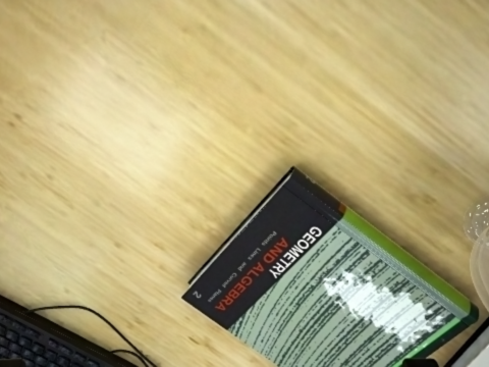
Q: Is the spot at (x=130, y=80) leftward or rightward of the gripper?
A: left
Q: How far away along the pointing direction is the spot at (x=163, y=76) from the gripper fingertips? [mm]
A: about 390 millimeters
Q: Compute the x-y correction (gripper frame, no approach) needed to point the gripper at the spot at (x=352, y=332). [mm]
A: 140 millimeters to the right and 291 millimeters down
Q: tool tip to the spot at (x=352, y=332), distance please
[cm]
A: about 44.5 centimeters
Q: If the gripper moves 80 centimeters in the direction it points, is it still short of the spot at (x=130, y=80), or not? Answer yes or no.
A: no
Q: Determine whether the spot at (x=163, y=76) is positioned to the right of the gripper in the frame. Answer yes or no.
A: no
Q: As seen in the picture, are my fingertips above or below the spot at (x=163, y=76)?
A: below
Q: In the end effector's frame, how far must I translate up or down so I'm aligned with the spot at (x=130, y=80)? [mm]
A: 39 millimeters down
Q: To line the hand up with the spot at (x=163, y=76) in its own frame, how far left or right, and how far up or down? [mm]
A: 59 millimeters to the left and 34 millimeters down
